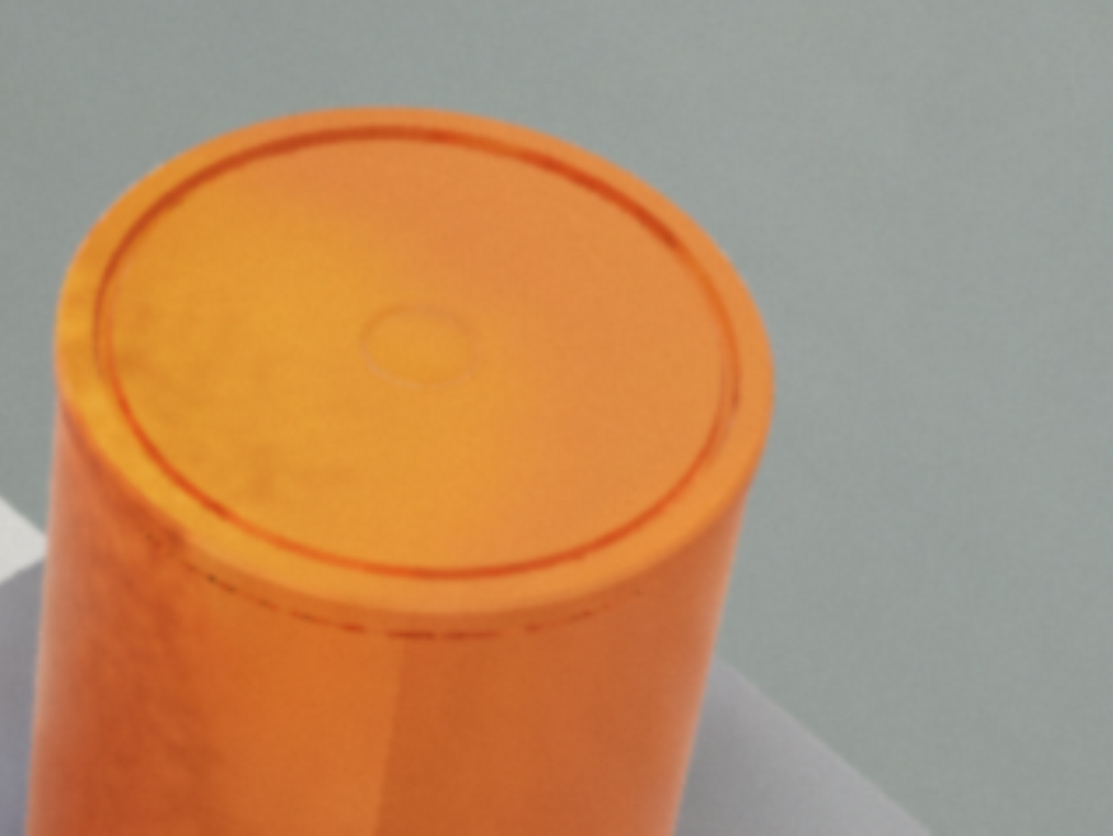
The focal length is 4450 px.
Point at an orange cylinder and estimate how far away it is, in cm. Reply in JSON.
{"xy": [271, 424], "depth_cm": 27.8}
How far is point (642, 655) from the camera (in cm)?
28.3
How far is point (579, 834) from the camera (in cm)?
29.2
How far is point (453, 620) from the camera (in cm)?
27.0
